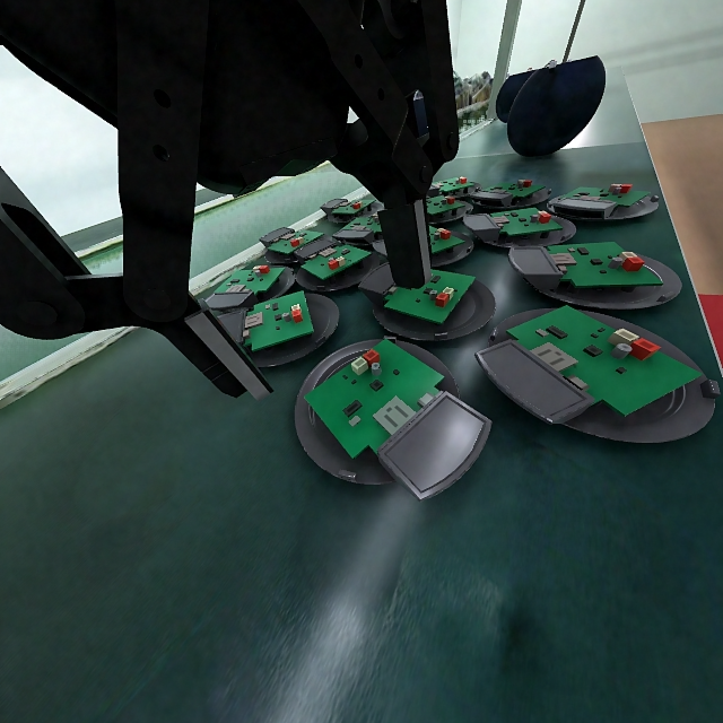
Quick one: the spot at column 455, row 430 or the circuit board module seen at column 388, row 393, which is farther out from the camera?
circuit board module seen at column 388, row 393

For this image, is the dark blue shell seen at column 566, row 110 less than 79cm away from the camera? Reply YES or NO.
YES.

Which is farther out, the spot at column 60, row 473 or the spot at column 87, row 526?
spot at column 60, row 473

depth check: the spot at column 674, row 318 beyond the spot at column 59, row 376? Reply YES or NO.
NO.

